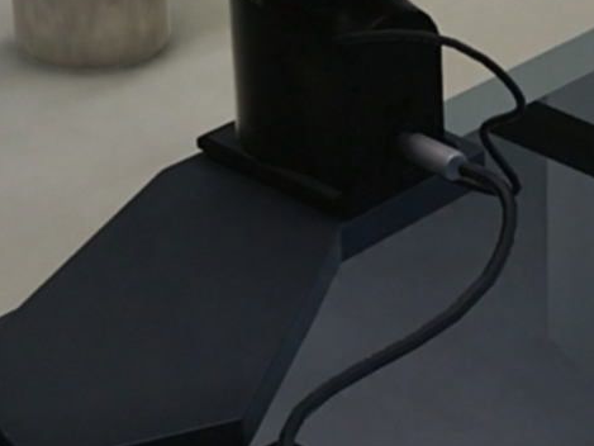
**Question:** I need to know which is nearer the camera, the spot at (521, 84) or the spot at (454, 314).
**Answer:** The spot at (454, 314)

**Question:** Which is closer to where the photo was taken from, the spot at (90, 387) or the spot at (175, 24)?
**Answer:** The spot at (90, 387)

**Question:** Where along the depth axis is the spot at (284, 193), counting from the camera?
**Answer:** 6 ft

